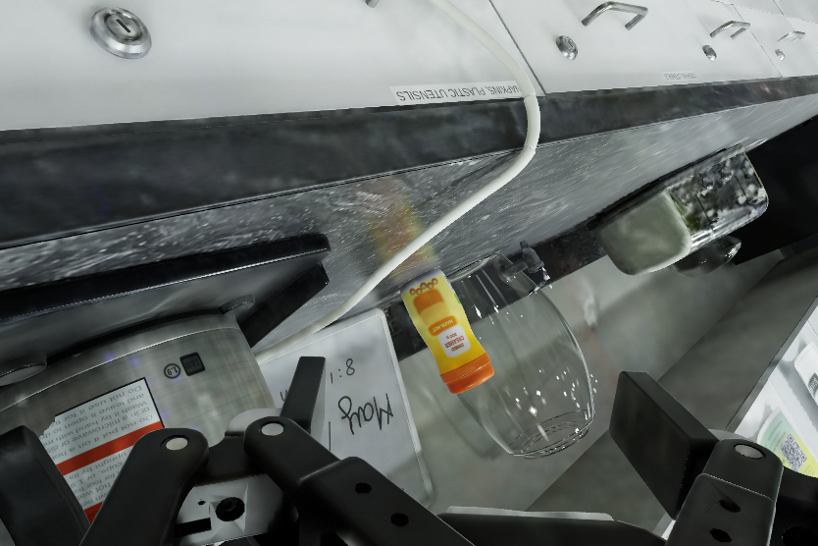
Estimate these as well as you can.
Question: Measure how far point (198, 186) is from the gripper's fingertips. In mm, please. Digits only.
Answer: 128

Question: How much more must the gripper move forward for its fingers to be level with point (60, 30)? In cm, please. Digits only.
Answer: 8.3

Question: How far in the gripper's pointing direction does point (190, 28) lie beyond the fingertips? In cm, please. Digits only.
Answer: 12.5

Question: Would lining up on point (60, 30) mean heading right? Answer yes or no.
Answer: No

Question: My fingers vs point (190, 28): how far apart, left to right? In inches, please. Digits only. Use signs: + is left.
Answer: 4.7

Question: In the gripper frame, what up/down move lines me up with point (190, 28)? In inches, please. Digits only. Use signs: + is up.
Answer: 4.7

